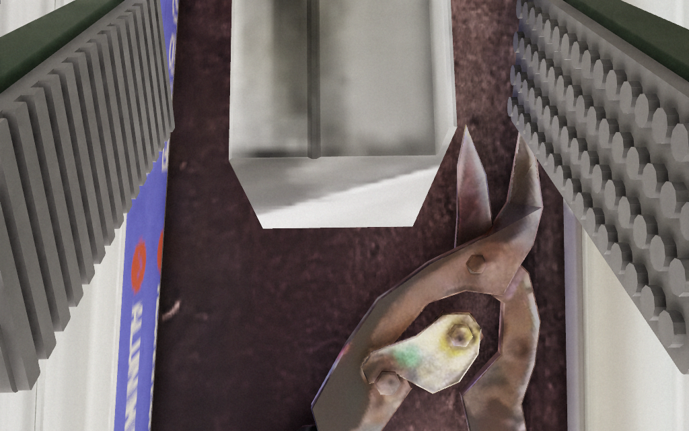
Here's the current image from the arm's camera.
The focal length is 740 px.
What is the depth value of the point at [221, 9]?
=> approximately 29.6 centimeters
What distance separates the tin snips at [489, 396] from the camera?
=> approximately 28.5 centimeters
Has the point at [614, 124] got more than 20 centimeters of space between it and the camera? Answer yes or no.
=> no
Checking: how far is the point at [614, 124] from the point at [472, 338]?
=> approximately 20.6 centimeters
